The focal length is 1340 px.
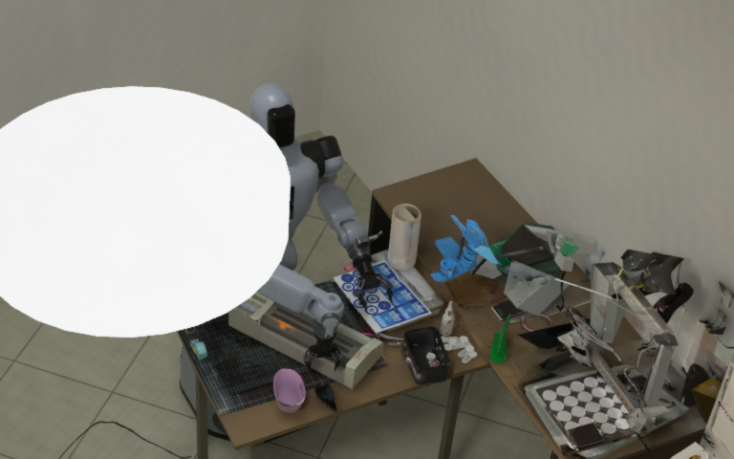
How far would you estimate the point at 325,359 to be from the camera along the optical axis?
438.3cm

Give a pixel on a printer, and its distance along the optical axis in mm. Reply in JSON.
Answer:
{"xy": [604, 319], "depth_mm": 4368}

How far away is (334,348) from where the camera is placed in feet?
13.78

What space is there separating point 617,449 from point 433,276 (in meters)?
0.85

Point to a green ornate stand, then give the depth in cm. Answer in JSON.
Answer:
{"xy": [502, 357], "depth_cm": 449.3}

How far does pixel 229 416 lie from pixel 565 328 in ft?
3.81

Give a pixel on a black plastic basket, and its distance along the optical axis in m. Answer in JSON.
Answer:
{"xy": [423, 377], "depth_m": 4.389}

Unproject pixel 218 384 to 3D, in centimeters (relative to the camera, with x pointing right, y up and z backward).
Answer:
(-48.4, -50.5, -435.4)

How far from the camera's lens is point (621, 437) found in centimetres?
422.6

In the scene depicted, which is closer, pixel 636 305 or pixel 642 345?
pixel 636 305

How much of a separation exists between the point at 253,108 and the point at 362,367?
2.988ft

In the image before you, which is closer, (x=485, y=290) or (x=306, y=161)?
(x=306, y=161)

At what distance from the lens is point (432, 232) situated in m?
4.96

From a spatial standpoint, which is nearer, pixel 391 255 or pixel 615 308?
pixel 615 308

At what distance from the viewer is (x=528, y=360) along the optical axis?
4506 millimetres

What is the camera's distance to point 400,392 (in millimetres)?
4397

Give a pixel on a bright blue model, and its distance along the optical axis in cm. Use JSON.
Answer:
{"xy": [485, 263], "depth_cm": 474.1}

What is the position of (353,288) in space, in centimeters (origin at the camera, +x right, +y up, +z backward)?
(-4.8, -20.4, -464.8)

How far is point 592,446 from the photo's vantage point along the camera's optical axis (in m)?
4.14

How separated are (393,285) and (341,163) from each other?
1.574 ft

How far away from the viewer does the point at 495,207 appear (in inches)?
200.25

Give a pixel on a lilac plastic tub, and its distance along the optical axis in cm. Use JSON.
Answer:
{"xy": [289, 383], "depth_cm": 435.0}
